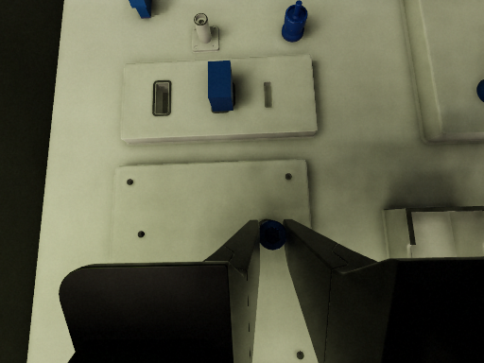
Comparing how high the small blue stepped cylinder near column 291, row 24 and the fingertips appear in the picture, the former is higher.
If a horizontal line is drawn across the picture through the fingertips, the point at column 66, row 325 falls below it.
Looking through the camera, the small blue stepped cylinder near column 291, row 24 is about 14 cm away.
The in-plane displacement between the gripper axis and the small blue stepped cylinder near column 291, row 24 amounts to 2 cm to the right and 11 cm up.
